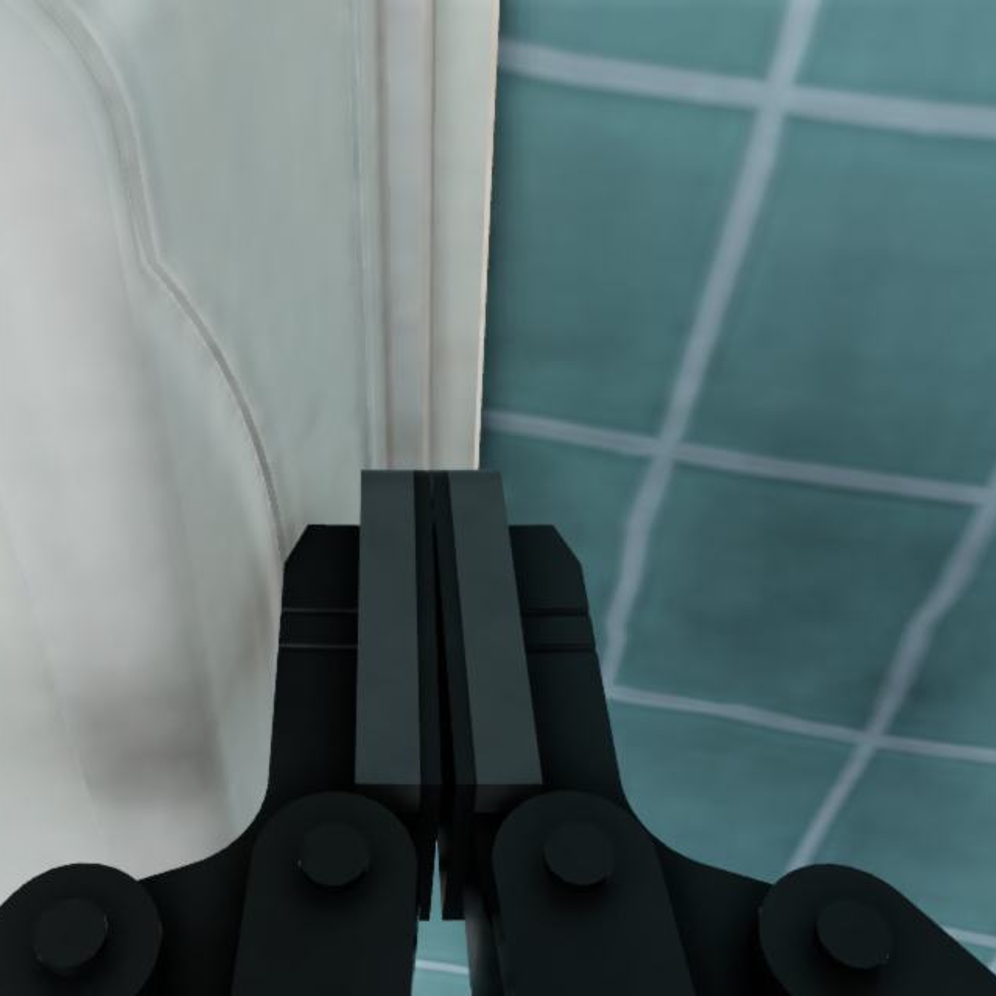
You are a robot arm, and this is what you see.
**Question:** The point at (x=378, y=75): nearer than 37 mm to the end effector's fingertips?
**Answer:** nope

